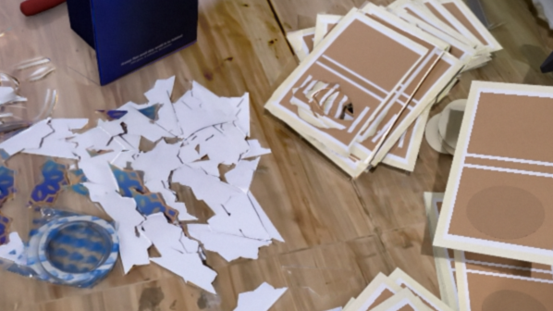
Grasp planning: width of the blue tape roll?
Approximately 12.2 cm.
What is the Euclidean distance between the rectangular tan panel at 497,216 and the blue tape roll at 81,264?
Just about 53.5 cm.
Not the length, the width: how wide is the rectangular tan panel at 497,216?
It measures about 9.6 cm.
